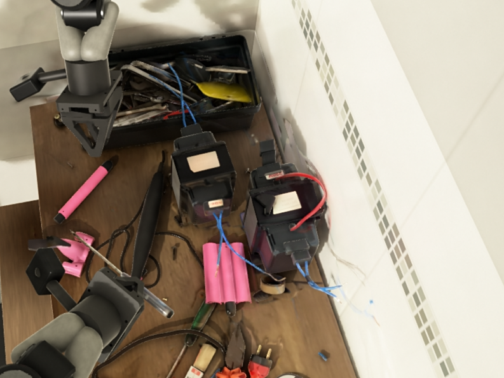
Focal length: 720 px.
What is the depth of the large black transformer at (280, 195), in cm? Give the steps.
Actual span ~ 22.1 cm
Endpoints: (270, 139), (294, 269)
Apparent span = sqrt((294 - 270)**2 + (269 - 139)**2) = 132 px
Distance = focal length * actual span / apparent span = 720 * 22.1 / 132 = 120.5 cm
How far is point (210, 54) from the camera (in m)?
1.407
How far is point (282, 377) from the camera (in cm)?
114.1
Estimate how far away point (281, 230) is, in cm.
114.0
